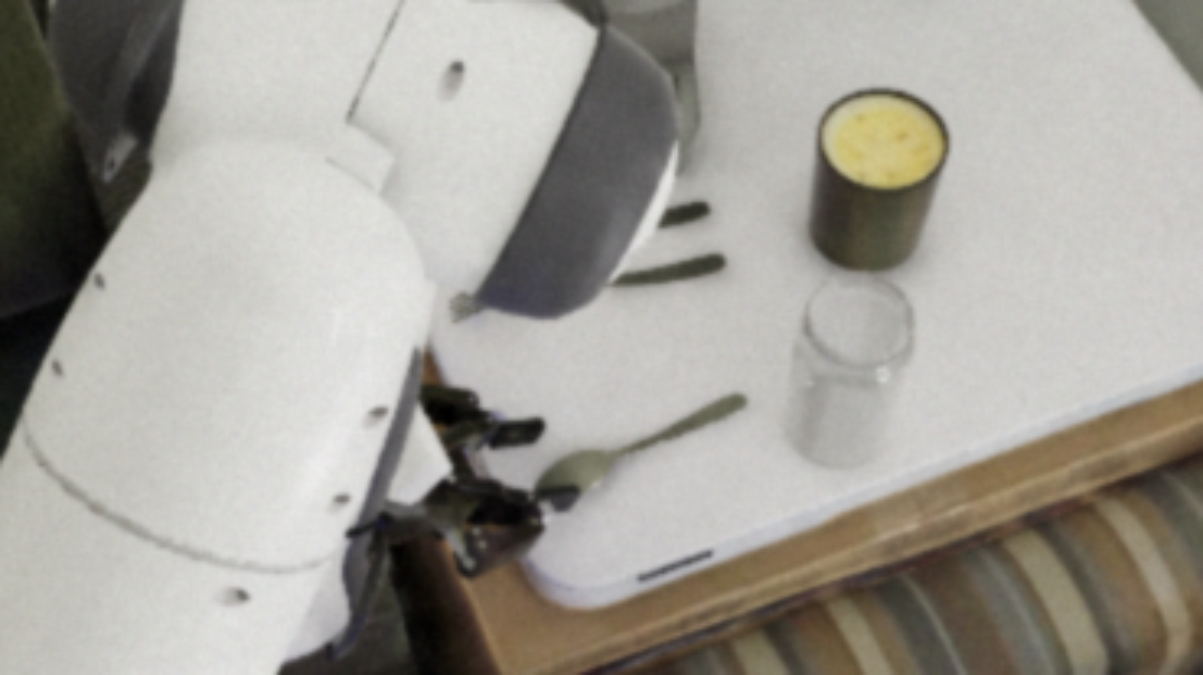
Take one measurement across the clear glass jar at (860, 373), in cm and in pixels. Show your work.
Actual size: about 7.1 cm
Edges: (792, 354), (902, 385)
Size in pixels = sqrt((902 - 792)^2 + (385 - 354)^2) = 114 px
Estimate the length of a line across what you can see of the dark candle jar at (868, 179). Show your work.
Actual size: about 8.5 cm
Edges: (812, 172), (938, 188)
Size in pixels = sqrt((938 - 812)^2 + (188 - 172)^2) = 127 px
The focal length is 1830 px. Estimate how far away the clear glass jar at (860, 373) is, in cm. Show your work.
Distance = focal length * actual size / size in pixels = 1830 * 7.1 / 114 = 114.0 cm
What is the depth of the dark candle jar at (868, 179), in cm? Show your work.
Distance = focal length * actual size / size in pixels = 1830 * 8.5 / 127 = 122.5 cm
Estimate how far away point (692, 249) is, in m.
1.330
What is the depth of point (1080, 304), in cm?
129.1
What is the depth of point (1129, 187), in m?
1.339
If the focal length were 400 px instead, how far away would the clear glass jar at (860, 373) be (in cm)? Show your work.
Distance = focal length * actual size / size in pixels = 400 * 7.1 / 114 = 24.9 cm
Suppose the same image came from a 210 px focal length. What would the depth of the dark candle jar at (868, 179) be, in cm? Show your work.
Distance = focal length * actual size / size in pixels = 210 * 8.5 / 127 = 14.1 cm
